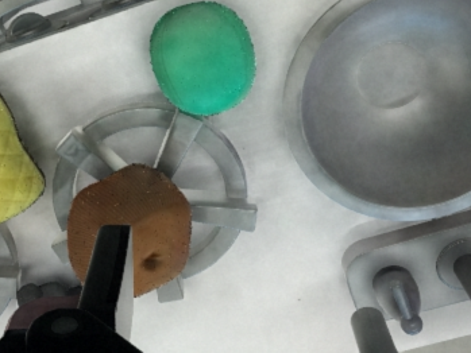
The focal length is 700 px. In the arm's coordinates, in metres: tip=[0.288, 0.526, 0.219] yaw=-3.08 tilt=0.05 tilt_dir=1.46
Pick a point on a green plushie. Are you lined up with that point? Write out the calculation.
Green plushie: at (215, 54)
Going straight down, the gripper lands at: (243, 8)
Error right in the picture ≈ -0.018 m
Error up in the picture ≈ -0.015 m
Picture right, in the arm's axes = (cos(yaw), sin(yaw)) = (cos(-3.08), sin(-3.08)) = (-0.998, -0.062)
Picture up, in the arm's axes = (-sin(yaw), cos(yaw)) = (0.062, -0.998)
Move = error right × picture right + error up × picture up = -0.018 × (-0.998, -0.062) + (-0.015) × (0.062, -0.998) = (0.017, 0.016) m
New position = tip + move = (0.288, 0.526) + (0.017, 0.016) = (0.305, 0.542) m
Length of the move = √(0.017² + 0.016²) = 0.023 m
Lined up (within 0.02 m)? 0.023 ≥ 0.02, so no
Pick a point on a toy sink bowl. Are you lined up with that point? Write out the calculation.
Toy sink bowl: at (398, 53)
Going straight down, the gripper lands at: (243, 8)
Error right in the picture ≈ 0.112 m
Error up in the picture ≈ -0.040 m
Picture right, in the arm's axes = (cos(yaw), sin(yaw)) = (cos(-3.08), sin(-3.08)) = (-0.998, -0.062)
Picture up, in the arm's axes = (-sin(yaw), cos(yaw)) = (0.062, -0.998)
Move = error right × picture right + error up × picture up = 0.112 × (-0.998, -0.062) + (-0.040) × (0.062, -0.998) = (-0.114, 0.033) m
New position = tip + move = (0.288, 0.526) + (-0.114, 0.033) = (0.174, 0.559) m
Length of the move = √((-0.114)² + 0.033²) = 0.119 m
Lined up (within 0.02 m)? 0.119 ≥ 0.02, so no
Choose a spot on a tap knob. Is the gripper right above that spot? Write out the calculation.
Tap knob: at (394, 293)
Going straight down, the gripper lands at: (243, 8)
Error right in the picture ≈ 0.092 m
Error up in the picture ≈ -0.162 m
Picture right, in the arm's axes = (cos(yaw), sin(yaw)) = (cos(-3.08), sin(-3.08)) = (-0.998, -0.062)
Picture up, in the arm's axes = (-sin(yaw), cos(yaw)) = (0.062, -0.998)
Move = error right × picture right + error up × picture up = 0.092 × (-0.998, -0.062) + (-0.162) × (0.062, -0.998) = (-0.102, 0.156) m
New position = tip + move = (0.288, 0.526) + (-0.102, 0.156) = (0.186, 0.682) m
Length of the move = √((-0.102)² + 0.156²) = 0.186 m
Lined up (within 0.02 m)? 0.186 ≥ 0.02, so no
